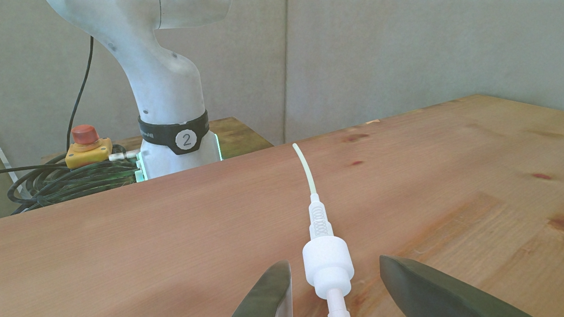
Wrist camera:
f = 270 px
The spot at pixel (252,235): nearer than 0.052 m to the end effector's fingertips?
no
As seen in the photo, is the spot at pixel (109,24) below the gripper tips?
No.
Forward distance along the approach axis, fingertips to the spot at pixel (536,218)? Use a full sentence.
The approach depth from the fingertips to the spot at pixel (536,218) is about 66 mm.
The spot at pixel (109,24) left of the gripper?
yes
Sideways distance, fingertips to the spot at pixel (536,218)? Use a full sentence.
Lining my fingers up with the spot at pixel (536,218) takes a sideways move of 176 mm to the right.
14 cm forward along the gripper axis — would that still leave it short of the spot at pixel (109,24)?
yes
